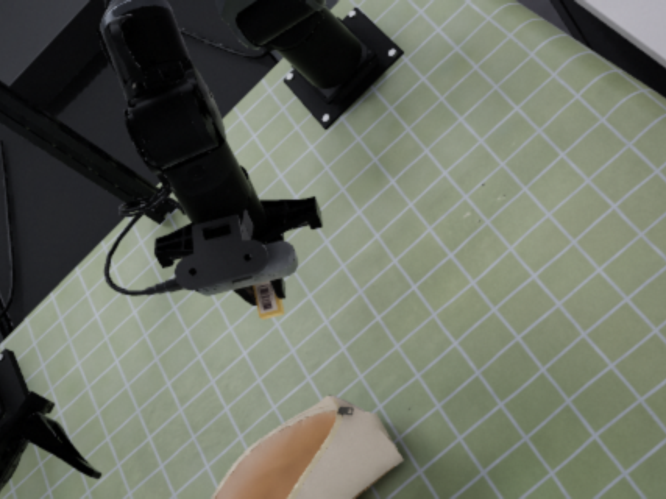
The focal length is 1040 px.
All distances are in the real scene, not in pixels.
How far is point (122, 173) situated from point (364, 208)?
292 millimetres

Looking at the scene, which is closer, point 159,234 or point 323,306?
point 323,306

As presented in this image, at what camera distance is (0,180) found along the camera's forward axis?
1.540m

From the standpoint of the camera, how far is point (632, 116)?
0.974m

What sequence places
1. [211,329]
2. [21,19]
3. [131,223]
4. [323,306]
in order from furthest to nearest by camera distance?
1. [21,19]
2. [211,329]
3. [323,306]
4. [131,223]

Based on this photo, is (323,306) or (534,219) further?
(323,306)

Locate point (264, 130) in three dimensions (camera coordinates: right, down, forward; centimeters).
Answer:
(-8.2, -14.2, 123.5)

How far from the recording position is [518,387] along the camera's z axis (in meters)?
0.926

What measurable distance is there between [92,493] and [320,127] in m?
0.484

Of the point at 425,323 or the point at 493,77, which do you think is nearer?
the point at 425,323

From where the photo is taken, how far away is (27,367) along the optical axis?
1291 mm

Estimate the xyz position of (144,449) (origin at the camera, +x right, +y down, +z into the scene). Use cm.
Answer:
(-20.7, 21.9, 113.2)

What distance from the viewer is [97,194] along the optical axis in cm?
140.4

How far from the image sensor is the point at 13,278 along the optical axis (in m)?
1.413

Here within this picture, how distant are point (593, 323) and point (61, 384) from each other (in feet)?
2.146

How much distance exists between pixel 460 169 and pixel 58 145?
437 mm

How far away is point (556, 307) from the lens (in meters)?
0.938

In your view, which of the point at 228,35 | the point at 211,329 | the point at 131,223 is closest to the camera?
the point at 131,223

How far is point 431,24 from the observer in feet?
3.804

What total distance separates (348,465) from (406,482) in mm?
67

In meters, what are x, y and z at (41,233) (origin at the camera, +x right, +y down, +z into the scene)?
(-0.406, -0.023, 1.435)

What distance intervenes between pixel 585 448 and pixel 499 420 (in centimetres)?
8.3

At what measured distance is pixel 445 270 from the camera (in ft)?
3.338
